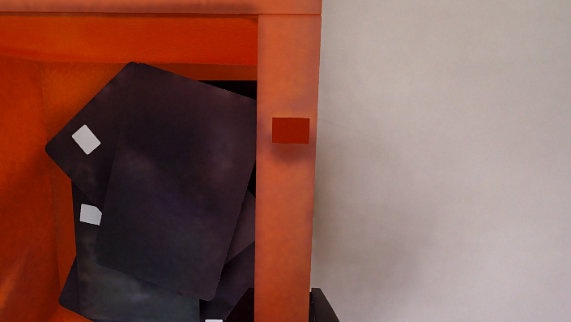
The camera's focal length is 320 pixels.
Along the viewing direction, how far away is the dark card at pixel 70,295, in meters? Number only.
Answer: 0.143
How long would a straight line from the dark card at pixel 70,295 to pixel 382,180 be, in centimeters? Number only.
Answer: 15.3
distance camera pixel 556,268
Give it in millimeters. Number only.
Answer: 162
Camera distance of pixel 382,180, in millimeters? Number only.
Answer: 157
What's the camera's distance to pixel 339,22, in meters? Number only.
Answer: 0.143
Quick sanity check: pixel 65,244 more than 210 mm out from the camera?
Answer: No
